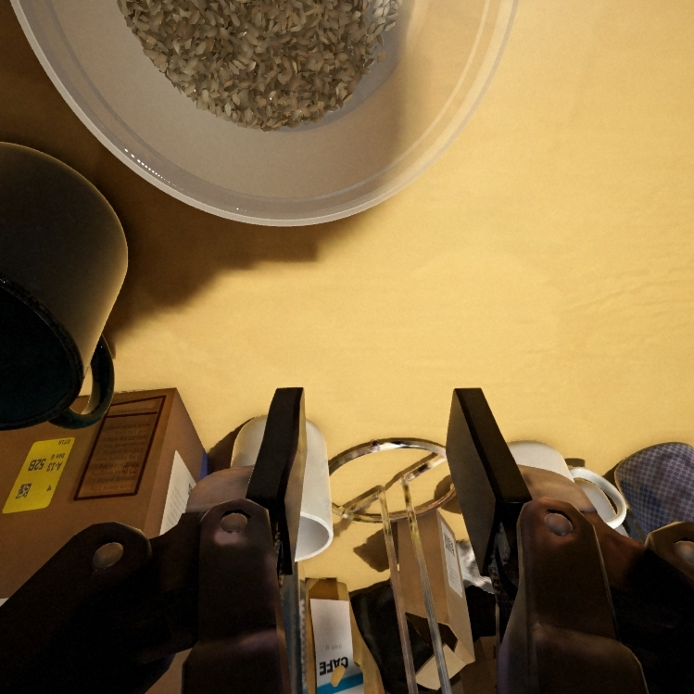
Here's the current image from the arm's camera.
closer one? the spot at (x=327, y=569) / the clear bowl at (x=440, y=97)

The clear bowl at (x=440, y=97).

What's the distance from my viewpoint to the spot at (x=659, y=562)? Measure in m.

0.072m.

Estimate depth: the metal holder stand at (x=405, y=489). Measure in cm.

42.3cm.

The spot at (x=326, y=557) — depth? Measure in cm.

55.1cm.

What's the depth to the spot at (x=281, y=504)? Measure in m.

0.086m.

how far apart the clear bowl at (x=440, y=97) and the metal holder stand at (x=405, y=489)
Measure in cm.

33.4cm.

